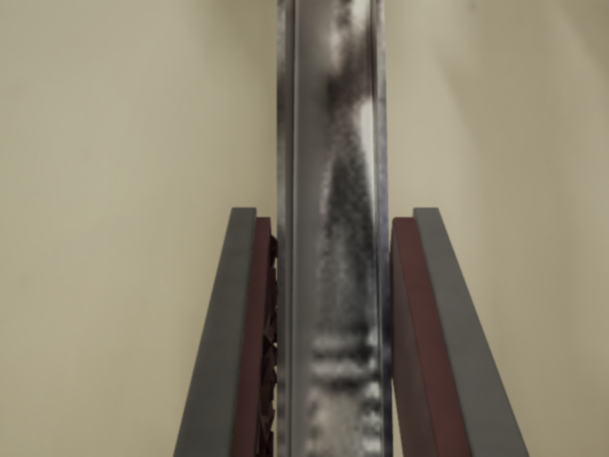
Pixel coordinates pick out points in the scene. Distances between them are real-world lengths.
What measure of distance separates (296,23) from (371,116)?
0.070 feet

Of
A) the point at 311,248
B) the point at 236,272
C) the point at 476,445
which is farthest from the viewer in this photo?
the point at 311,248

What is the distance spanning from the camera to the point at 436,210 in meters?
0.099

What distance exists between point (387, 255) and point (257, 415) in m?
0.035

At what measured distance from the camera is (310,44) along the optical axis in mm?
119

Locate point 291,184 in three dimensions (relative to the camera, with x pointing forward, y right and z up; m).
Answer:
(0.112, -0.002, 0.007)

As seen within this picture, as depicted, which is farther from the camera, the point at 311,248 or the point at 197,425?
the point at 311,248

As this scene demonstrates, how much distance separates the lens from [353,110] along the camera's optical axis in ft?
0.378

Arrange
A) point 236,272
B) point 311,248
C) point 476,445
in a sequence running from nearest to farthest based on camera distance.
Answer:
point 476,445 → point 236,272 → point 311,248

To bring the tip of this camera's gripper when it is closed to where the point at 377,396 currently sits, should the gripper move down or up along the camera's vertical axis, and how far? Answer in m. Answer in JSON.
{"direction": "down", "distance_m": 0.018}

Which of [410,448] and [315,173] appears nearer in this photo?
[410,448]

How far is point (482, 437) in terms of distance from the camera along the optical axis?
0.066 meters

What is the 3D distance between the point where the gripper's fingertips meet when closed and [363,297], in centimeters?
0.7

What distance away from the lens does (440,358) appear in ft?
0.248

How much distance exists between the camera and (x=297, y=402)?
0.341 feet

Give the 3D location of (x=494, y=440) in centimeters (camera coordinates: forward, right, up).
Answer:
(6.6, 1.8, -2.0)

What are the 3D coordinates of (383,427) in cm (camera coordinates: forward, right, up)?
(9.6, 1.1, -2.7)

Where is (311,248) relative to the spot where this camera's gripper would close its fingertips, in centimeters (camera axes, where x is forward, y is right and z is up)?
(0.5, -0.3, 0.3)

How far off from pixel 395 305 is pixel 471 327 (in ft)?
0.059

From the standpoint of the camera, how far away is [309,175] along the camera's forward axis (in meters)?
0.113

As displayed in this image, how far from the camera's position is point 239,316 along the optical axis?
0.264 ft

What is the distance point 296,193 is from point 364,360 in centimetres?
2.8

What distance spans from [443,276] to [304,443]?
34 millimetres

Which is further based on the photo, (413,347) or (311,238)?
(311,238)

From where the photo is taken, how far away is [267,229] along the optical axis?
0.314 feet
